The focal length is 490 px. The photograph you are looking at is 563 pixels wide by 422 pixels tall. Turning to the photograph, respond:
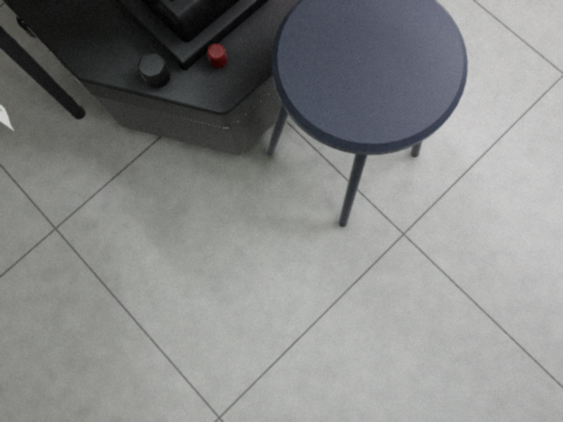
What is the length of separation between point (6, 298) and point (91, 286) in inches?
7.98

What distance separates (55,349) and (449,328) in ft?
2.997

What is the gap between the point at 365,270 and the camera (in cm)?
116.3

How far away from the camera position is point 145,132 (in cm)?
122.0

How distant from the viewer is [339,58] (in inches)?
30.79

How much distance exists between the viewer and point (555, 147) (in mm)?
1219

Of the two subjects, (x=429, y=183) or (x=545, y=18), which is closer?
(x=429, y=183)

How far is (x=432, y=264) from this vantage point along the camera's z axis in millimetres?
1162

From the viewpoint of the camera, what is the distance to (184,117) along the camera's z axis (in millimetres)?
1028

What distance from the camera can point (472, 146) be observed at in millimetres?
1225

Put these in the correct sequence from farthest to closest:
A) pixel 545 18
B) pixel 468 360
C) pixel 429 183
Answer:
pixel 545 18 > pixel 429 183 > pixel 468 360

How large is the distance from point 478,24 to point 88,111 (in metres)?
1.048

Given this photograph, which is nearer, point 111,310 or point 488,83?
point 111,310

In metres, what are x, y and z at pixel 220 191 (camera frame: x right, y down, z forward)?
(-0.151, -0.049, 1.215)

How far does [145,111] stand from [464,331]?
87.2 cm

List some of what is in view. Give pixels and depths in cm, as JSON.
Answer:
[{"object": "stool", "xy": [392, 79], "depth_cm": 77.2}]

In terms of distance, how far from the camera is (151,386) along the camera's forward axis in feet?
3.664

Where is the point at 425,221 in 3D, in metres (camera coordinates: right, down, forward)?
(0.348, 0.024, 1.186)
